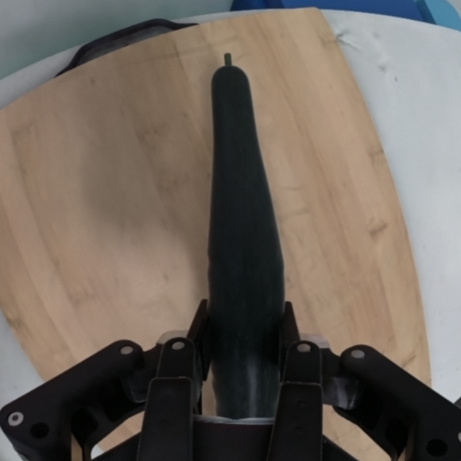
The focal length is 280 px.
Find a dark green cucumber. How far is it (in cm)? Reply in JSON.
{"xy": [240, 357], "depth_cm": 10.8}
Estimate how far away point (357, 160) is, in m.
0.227
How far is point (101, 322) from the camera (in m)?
0.176
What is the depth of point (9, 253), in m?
0.154
